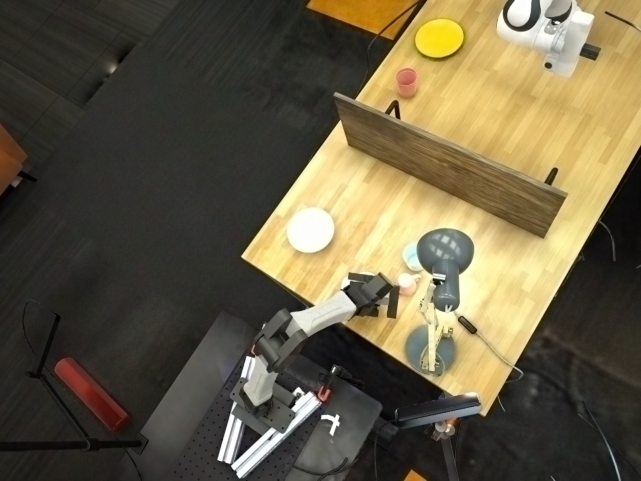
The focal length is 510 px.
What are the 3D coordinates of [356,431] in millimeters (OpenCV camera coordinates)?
(103, 547, 1463)

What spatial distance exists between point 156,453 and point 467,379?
95.9cm

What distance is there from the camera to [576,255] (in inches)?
59.37

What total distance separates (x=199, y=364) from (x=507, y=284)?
987 millimetres

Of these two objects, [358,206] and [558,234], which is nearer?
[558,234]

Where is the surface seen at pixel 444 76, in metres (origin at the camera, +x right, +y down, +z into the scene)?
(0.442, -0.581, 1.816)

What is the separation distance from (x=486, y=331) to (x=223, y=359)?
808 millimetres

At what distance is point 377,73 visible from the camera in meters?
1.881

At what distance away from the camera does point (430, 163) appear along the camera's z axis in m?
1.545

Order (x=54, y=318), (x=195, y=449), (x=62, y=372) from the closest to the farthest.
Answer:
(x=54, y=318) → (x=195, y=449) → (x=62, y=372)

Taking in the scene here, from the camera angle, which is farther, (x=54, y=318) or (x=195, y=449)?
(x=195, y=449)

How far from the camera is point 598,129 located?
1.629m

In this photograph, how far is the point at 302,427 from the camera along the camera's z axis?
1.489m

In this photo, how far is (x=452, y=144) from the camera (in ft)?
4.580

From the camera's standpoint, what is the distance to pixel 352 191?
1.736 m

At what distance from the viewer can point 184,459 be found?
152.3cm

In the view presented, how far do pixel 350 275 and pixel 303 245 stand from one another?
26.0cm
